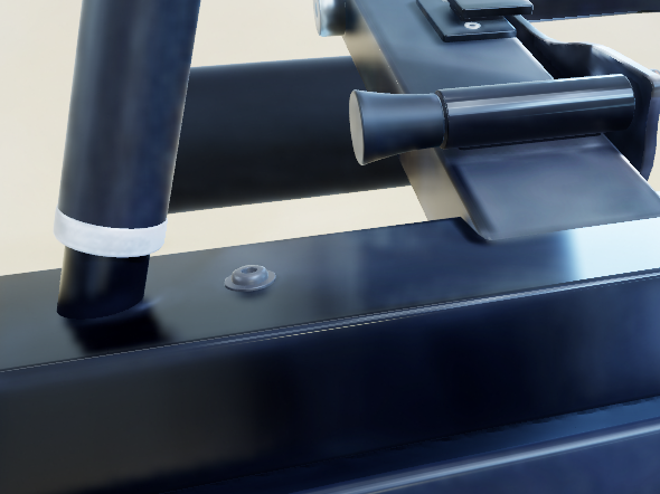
Prompt: The black knob @ (417, 130) — depth?
Response: 31.6 cm

Prompt: the black knob @ (417, 130) how wide
Response: 2.5 cm

Prompt: longest dimension the black knob @ (417, 130)
Response: 4.1 cm

